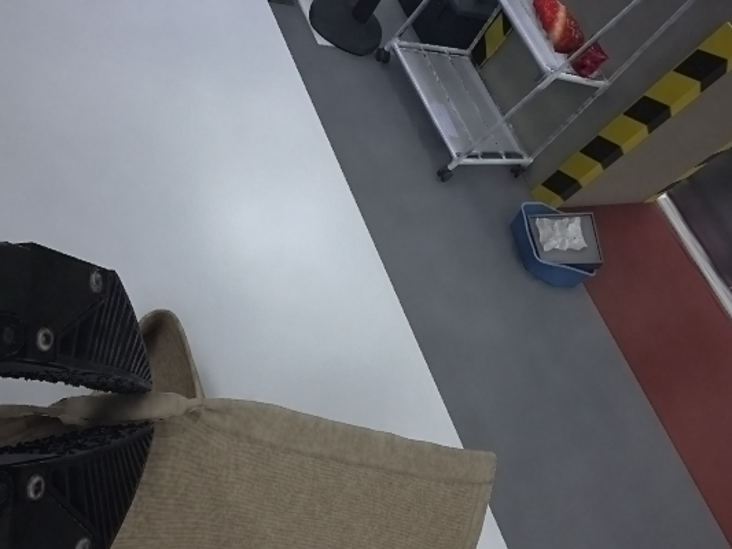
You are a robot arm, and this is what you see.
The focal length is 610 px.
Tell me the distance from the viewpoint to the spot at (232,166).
About 1.8ft.

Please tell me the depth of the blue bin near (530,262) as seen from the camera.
About 6.5ft.

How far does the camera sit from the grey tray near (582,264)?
About 6.7ft.

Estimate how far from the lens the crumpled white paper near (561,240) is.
About 6.7ft.

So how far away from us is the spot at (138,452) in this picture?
About 0.6ft.

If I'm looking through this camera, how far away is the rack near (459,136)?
About 6.8ft.

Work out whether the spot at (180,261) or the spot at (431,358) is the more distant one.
The spot at (431,358).

